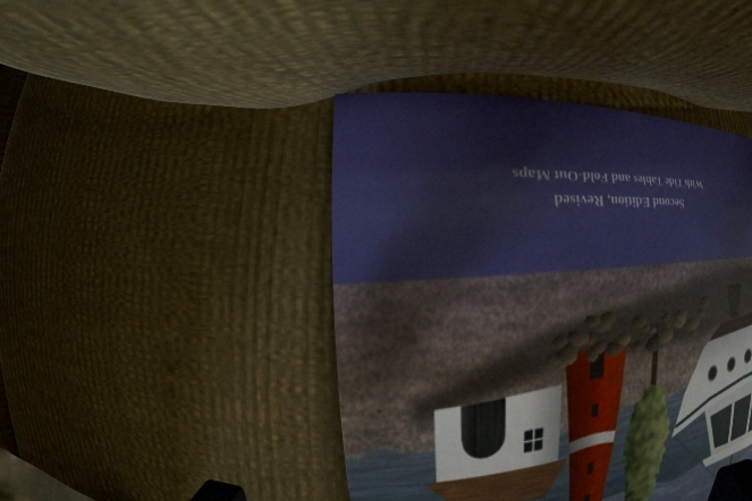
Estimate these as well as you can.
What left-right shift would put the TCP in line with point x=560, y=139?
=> Maybe 2.2 cm right.
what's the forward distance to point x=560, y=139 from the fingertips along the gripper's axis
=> That'd be 3.4 cm.
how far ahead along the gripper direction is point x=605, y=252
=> 3.2 cm ahead.
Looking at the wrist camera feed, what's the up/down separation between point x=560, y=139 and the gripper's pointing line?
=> 7.6 cm up relative to the gripper axis.
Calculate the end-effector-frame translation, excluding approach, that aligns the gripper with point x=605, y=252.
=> Just 3.3 cm right and 4.7 cm up.
